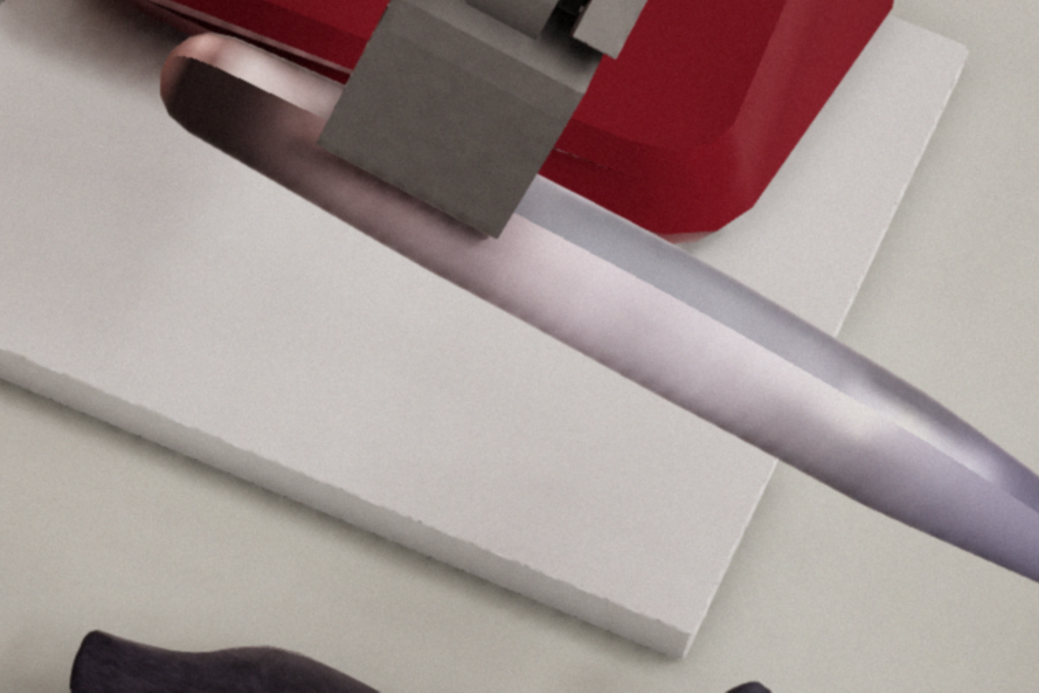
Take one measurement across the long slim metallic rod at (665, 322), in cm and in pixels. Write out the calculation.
True span ≈ 2.4 cm
Edge pixels: (633, 382), (700, 259)
Apparent span = √((700 − 633)² + (382 − 259)²) = 140 px
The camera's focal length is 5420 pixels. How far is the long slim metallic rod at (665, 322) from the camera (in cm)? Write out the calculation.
Distance = focal length × true span ÷ apparent span = 5420 × 2.4 ÷ 140 = 92.9 cm
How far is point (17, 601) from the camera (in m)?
1.059
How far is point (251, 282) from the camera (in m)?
1.135
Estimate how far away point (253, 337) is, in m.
1.122
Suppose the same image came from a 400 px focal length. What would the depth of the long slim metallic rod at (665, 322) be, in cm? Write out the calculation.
Distance = focal length × true span ÷ apparent span = 400 × 2.4 ÷ 140 = 6.9 cm
